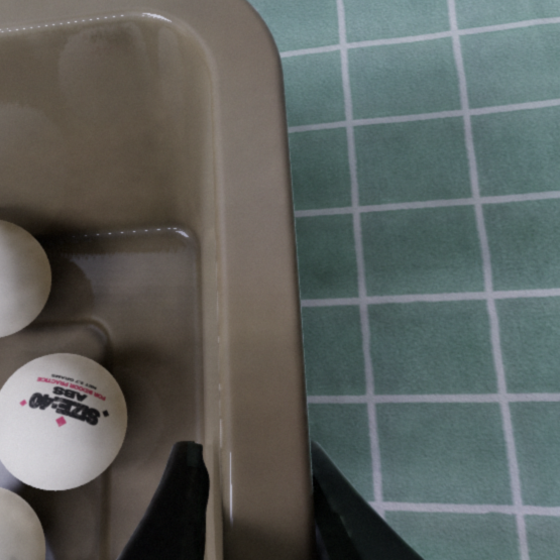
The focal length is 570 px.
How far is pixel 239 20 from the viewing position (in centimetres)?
11.8

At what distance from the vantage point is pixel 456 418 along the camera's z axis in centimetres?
23.0

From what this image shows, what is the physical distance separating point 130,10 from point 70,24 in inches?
0.57

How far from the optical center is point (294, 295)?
0.340ft

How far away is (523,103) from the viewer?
0.255 metres

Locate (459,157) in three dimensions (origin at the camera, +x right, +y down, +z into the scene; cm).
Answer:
(7.3, -5.1, 25.3)

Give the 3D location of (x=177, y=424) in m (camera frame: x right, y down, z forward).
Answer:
(-0.035, 0.048, 0.185)

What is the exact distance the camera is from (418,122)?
0.841 feet

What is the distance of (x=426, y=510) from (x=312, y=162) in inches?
5.74

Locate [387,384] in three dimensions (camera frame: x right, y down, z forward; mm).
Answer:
(41, 41, 234)

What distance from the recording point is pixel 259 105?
0.113 meters

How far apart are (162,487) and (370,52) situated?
8.88 inches

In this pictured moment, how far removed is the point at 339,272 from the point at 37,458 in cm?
14.1

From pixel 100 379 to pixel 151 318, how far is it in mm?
38

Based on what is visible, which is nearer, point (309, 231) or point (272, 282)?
point (272, 282)

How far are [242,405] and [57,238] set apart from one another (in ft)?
0.441

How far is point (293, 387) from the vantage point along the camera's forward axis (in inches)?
3.92

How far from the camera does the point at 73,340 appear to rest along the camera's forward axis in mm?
192

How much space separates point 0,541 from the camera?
0.147m

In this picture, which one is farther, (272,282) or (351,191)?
(351,191)
